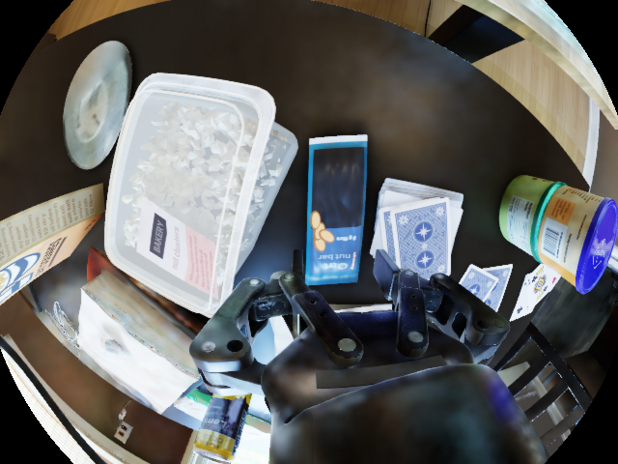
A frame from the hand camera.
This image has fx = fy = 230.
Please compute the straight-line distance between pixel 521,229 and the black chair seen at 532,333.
approx 0.715 m

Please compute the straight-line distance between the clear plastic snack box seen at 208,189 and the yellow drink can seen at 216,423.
approx 0.288 m

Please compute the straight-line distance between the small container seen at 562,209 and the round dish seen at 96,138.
approx 0.506 m

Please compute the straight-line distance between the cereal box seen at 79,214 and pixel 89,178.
approx 0.069 m

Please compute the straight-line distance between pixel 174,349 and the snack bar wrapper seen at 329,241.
approx 0.214 m

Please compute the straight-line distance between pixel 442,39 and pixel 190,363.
approx 0.591 m

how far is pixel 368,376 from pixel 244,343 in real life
0.044 m

